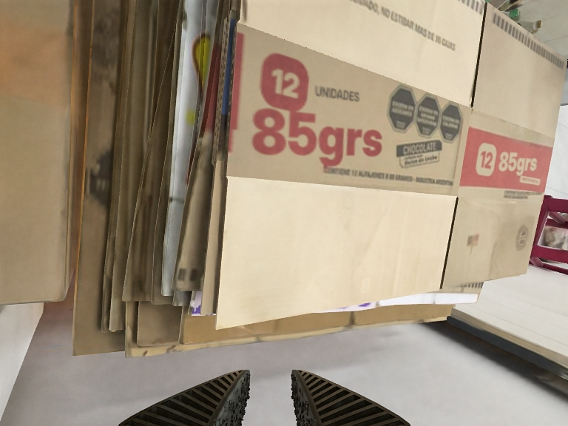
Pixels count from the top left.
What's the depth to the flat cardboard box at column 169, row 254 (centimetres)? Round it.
24 centimetres
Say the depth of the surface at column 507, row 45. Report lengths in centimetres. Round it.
30 centimetres
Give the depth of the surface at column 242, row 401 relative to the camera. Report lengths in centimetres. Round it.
11 centimetres
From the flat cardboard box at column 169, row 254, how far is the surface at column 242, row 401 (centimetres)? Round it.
15 centimetres
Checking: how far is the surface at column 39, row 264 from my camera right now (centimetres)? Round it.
26 centimetres
